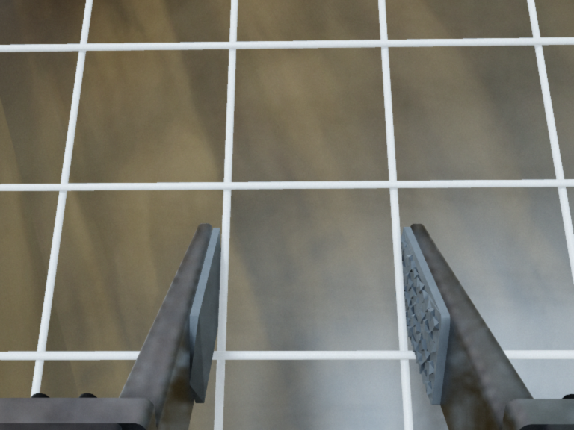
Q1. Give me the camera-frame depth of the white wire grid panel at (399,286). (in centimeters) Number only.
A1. 17.6

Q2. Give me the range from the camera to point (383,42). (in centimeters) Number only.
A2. 20.2

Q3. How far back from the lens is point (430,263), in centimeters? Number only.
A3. 16.0

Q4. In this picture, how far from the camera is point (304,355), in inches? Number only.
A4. 6.6

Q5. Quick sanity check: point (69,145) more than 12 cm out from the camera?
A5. yes

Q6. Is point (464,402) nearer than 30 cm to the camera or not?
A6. yes

